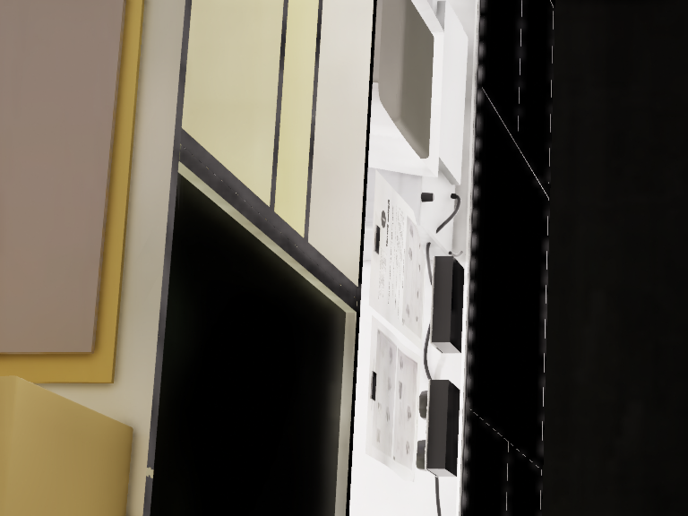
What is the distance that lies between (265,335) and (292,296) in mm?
116

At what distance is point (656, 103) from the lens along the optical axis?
13.556 feet

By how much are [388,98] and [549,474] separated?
1.431 m

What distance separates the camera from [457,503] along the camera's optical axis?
3.098m

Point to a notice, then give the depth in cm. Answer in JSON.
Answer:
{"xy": [398, 273], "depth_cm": 273.7}

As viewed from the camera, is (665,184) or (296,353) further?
(665,184)

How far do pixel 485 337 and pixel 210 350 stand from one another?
1395mm

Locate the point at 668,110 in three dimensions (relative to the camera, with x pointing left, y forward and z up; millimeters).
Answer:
(-735, 4119, 333)

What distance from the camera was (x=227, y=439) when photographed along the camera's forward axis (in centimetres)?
205.0

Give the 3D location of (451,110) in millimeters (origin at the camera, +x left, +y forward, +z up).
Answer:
(-187, 3147, 255)

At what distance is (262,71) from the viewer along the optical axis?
2.213 meters

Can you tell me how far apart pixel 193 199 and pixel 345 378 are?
1.963ft

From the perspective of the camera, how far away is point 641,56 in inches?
164.20

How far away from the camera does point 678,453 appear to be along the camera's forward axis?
391.3 cm

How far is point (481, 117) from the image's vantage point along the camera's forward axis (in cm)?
334.0

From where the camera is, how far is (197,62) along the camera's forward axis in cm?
224.1

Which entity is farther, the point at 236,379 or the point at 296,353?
the point at 296,353

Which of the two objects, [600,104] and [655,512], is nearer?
[655,512]
